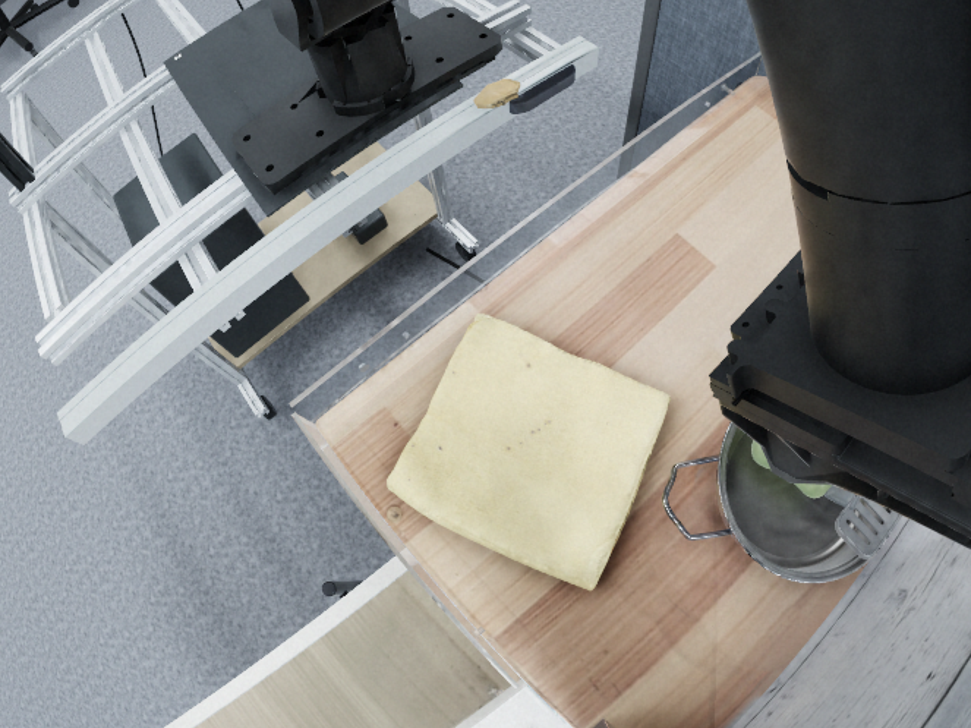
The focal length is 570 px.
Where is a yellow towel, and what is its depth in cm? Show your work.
Position in the image: (503, 447)
Opposite edges: (429, 405), (635, 496)
Apparent size = sqrt((635 - 429)^2 + (496 - 405)^2) = 225 px
Actual size ≈ 10.3 cm
Depth = focal length * actual size / apparent size = 570 * 10.3 / 225 = 26.1 cm
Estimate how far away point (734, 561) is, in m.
0.231
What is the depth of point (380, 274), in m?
1.001
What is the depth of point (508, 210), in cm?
105.2
